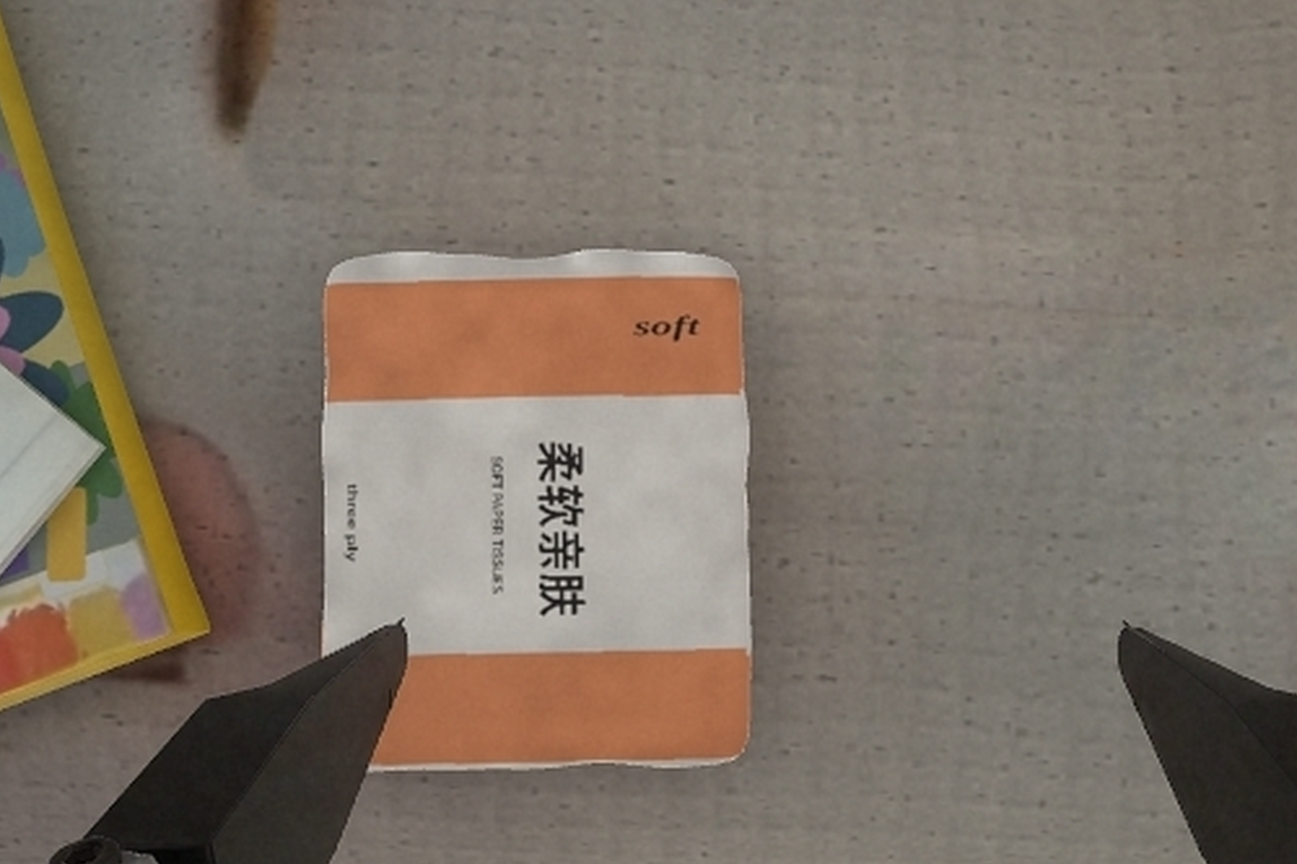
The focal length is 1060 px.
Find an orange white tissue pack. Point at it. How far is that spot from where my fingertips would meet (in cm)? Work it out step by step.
Where the fingertips would meet: pixel (758, 601), depth ≈ 16.6 cm
Orange white tissue pack: pixel (475, 400), depth ≈ 21.7 cm
Forward = object depth - fingertip depth = 21.7 - 16.6 = 5.1 cm
Right of the fingertips ≈ -5.7 cm
Down from the fingertips ≈ -3.7 cm
Straight-line distance = sqrt(forward^2 + right^2 + down^2) = sqrt(5.1^2 + (-5.7)^2 + (-3.7)^2) = 8.5 cm
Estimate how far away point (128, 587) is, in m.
0.238
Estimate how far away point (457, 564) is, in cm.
21.4
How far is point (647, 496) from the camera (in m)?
0.216
